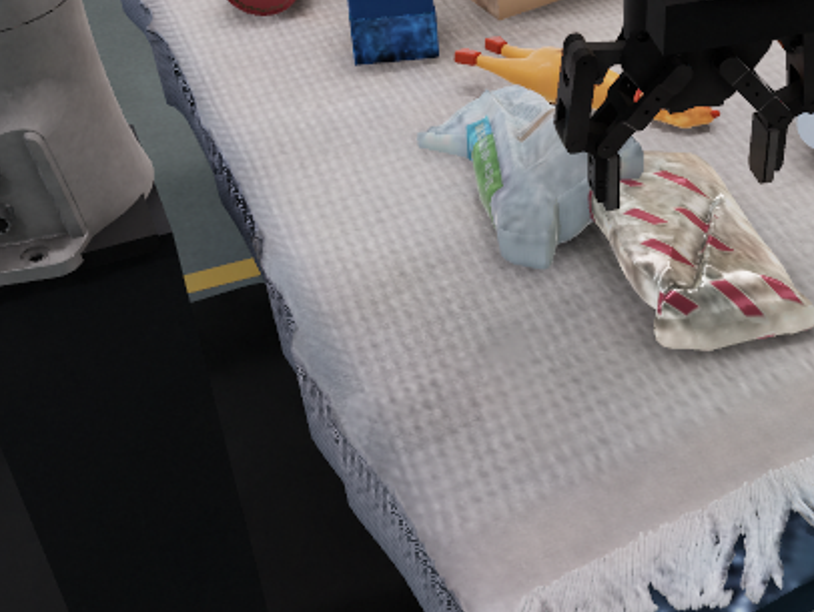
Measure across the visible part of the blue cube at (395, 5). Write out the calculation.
True span ≈ 6.1 cm
Opposite edges: (348, 10), (432, 2)
Span in the image = √((432 - 348)² + (10 - 2)²) = 84 px
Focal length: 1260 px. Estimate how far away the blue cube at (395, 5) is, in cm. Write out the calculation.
Depth = focal length × true span / span in the image = 1260 × 6.1 / 84 = 91.5 cm
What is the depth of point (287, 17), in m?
1.01
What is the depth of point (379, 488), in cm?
63.4
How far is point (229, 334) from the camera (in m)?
1.57
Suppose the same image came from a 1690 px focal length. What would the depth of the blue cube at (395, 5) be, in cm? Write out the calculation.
Depth = focal length × true span / span in the image = 1690 × 6.1 / 84 = 122.7 cm
